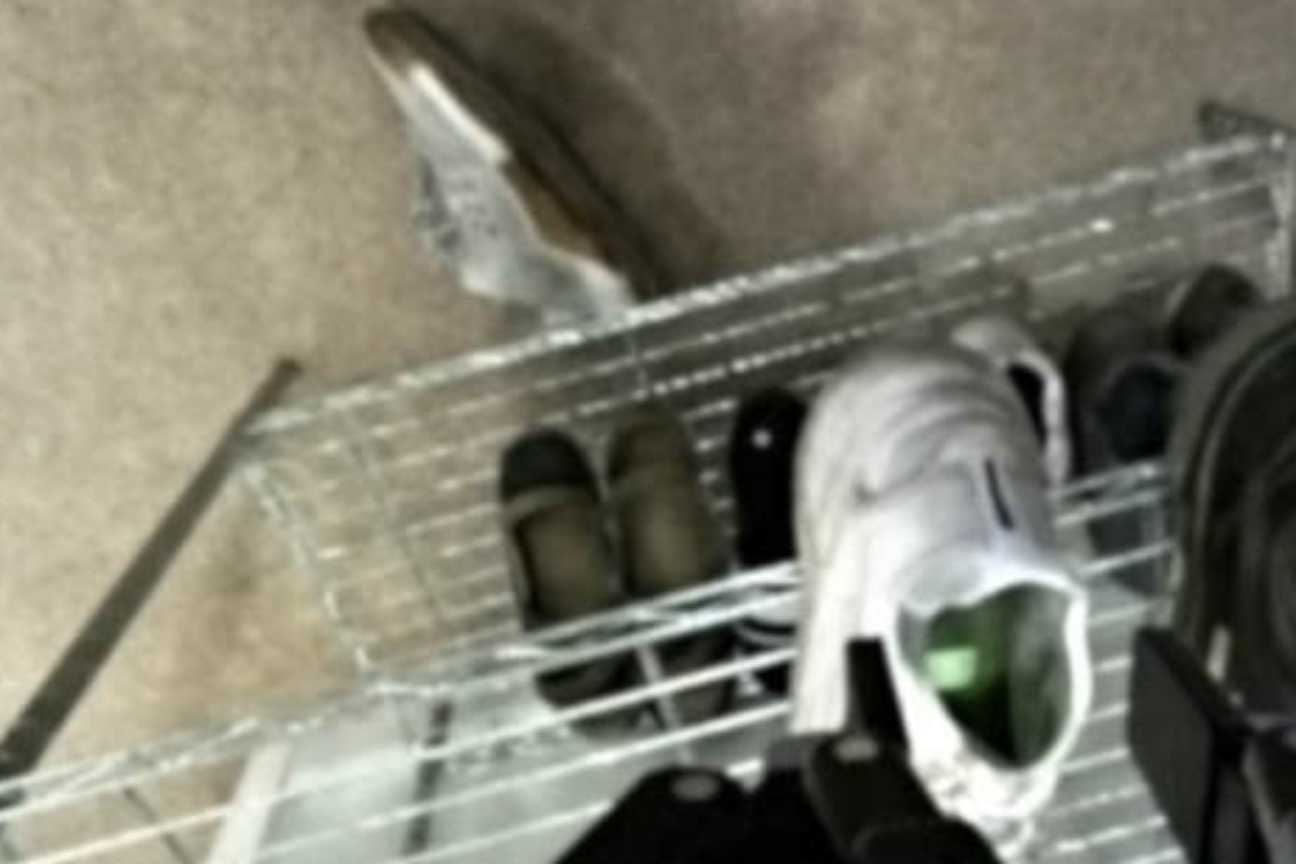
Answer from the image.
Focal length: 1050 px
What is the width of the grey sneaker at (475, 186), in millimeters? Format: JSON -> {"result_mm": 135}
